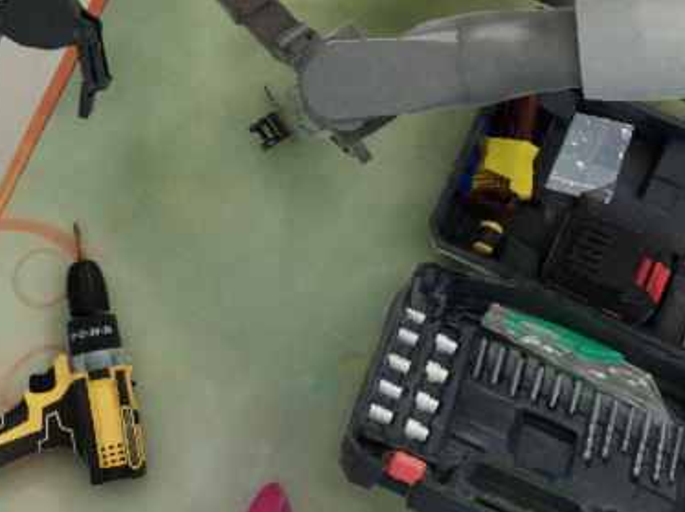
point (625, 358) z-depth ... 1.24 m.
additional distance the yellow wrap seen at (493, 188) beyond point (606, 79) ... 0.29 m.
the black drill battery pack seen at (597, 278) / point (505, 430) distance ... 0.17 m.
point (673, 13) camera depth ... 0.94 m.
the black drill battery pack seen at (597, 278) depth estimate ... 1.22 m.
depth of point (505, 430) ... 1.14 m.
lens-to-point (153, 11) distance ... 1.31 m.
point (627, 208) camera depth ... 1.27 m.
